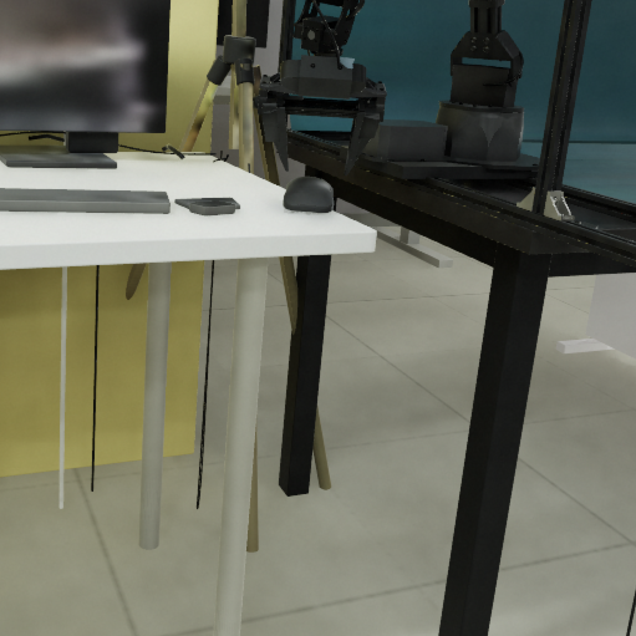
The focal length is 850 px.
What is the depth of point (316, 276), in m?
1.642
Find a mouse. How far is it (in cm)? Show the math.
Position in the image: (310, 188)
Edge pixels: (283, 194), (333, 194)
Size in pixels = 333 - 283 = 50 px
Real size ≈ 6.3 cm
Distance = focal length × real size / size in pixels = 850 × 6.3 / 50 = 107.1 cm
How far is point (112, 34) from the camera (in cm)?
129.3
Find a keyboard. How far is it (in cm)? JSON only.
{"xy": [74, 202], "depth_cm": 98.1}
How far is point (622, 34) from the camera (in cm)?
183.8
